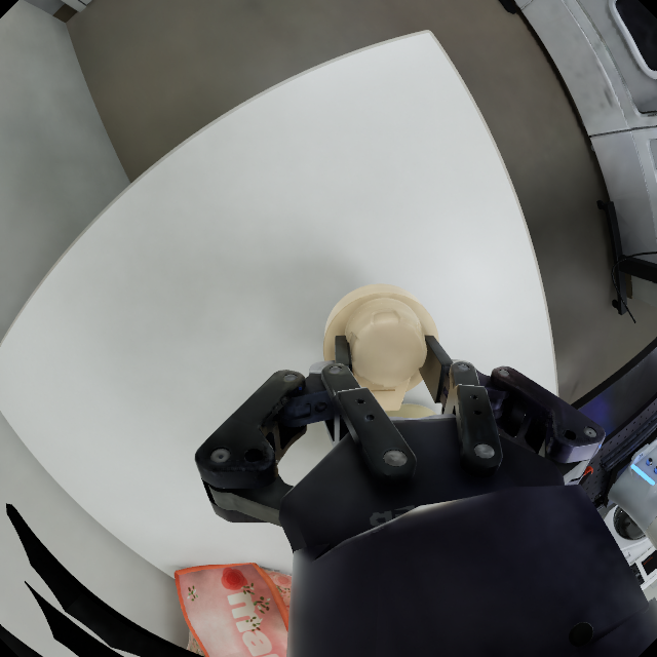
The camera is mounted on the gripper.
**Question:** Which one is more distant from the lens: point (258, 130) or point (439, 309)? Answer in a sentence.
**Answer:** Checking point (258, 130) against point (439, 309), the farther from the camera turns out to be point (439, 309).

**Question:** If you measured from the camera, would point (634, 196) or point (296, 160) be closer? Answer in a sentence.
**Answer:** Comparing how far point (634, 196) and point (296, 160) are from the camera, the nearer is point (296, 160).

**Question:** Which one's nearer, point (286, 555) or point (104, 362)? Answer in a sentence.
**Answer:** Of point (286, 555) and point (104, 362), the one in front from the camera's view is point (104, 362).

**Question:** How far off is point (296, 160) from point (104, 362) in metres? Answer in a sentence.
**Answer:** Taking depth into account, point (104, 362) and point (296, 160) are 0.271 m apart.

